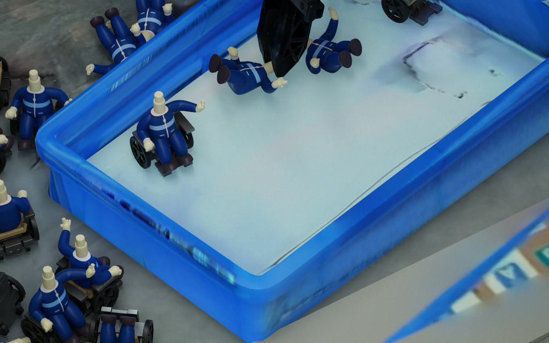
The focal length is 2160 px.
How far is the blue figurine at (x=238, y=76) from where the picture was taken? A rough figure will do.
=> 1.6 m
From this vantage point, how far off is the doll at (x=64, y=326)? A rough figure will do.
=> 1.5 m
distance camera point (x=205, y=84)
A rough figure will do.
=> 1.7 m
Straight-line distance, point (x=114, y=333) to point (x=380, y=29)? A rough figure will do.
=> 0.4 m
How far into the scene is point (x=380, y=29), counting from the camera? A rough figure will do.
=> 1.7 m
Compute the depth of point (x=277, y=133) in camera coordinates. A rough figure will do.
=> 1.6 m
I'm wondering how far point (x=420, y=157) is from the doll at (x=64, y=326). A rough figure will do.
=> 0.3 m
